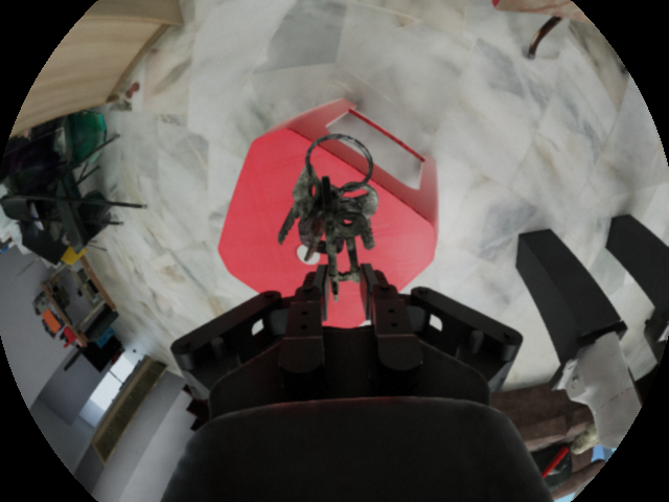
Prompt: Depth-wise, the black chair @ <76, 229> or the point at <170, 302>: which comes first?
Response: black chair @ <76, 229>

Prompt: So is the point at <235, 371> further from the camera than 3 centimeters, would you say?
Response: yes

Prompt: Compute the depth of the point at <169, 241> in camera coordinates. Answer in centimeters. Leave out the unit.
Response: 108.8

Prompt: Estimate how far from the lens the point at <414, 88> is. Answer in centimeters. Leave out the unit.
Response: 51.2

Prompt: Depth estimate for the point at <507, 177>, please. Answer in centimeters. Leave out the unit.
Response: 56.3

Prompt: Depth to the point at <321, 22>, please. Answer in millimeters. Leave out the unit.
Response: 451

